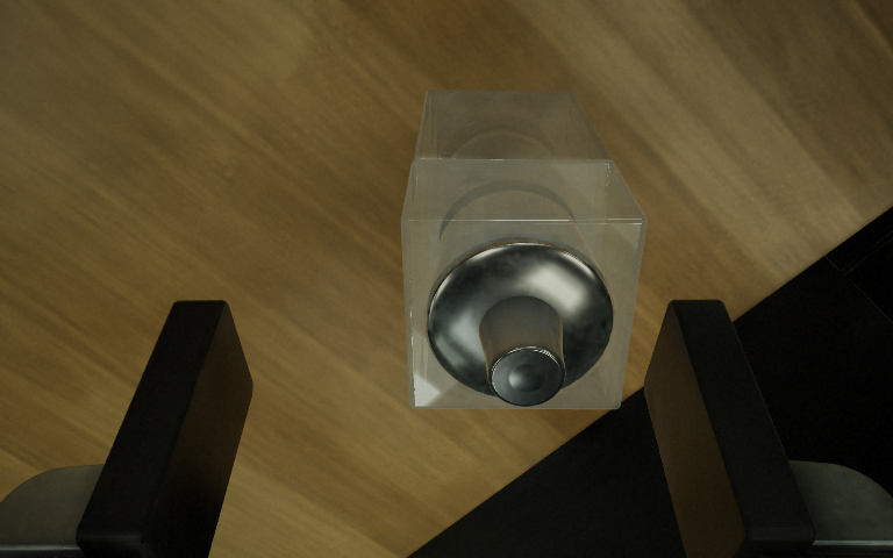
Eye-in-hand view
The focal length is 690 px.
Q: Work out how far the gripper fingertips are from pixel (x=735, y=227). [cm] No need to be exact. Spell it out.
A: Eleven centimetres
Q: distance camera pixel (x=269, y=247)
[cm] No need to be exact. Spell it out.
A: Nineteen centimetres
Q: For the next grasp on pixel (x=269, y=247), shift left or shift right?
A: Left
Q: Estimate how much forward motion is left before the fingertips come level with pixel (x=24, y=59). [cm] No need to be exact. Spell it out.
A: Eight centimetres
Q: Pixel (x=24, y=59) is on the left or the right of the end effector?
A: Left
